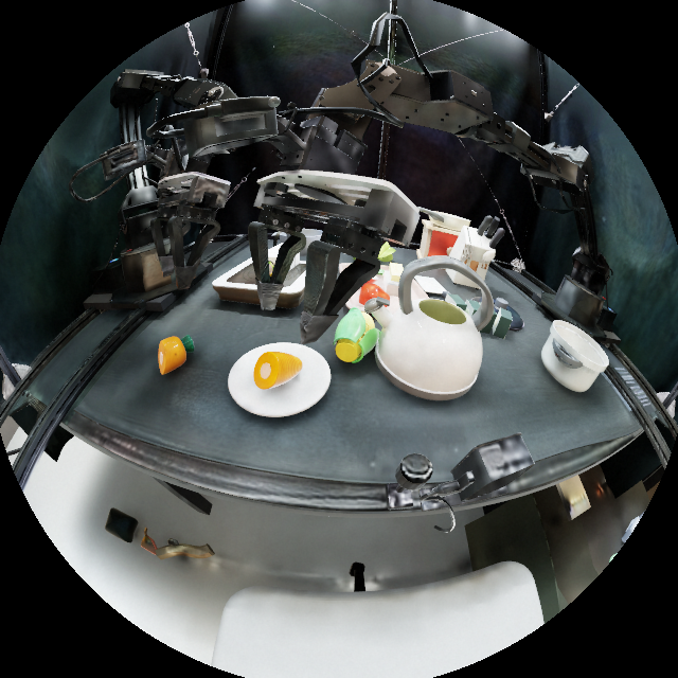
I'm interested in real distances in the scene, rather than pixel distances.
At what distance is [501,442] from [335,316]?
146mm

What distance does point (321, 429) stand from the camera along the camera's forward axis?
0.627 ft

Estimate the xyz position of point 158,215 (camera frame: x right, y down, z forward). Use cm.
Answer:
(-22.4, -15.3, 21.4)

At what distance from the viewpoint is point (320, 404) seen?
21.4 cm

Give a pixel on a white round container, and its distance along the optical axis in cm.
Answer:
(573, 353), 21.2 cm

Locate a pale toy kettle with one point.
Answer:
(451, 358)

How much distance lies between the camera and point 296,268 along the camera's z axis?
398 mm

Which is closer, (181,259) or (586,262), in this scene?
(181,259)

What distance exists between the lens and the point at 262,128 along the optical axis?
9.0 centimetres

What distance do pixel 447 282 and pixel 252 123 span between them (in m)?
0.519

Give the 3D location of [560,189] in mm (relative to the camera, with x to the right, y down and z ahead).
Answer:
(291, -197, 176)

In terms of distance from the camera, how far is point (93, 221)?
0.284m

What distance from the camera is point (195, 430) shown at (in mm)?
173

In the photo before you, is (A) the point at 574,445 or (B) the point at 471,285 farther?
(B) the point at 471,285

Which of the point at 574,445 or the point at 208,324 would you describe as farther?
the point at 208,324

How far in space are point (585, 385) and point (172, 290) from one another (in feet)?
2.126

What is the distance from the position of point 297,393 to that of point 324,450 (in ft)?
0.203

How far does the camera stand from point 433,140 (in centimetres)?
54.1

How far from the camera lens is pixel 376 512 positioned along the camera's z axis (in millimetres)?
139
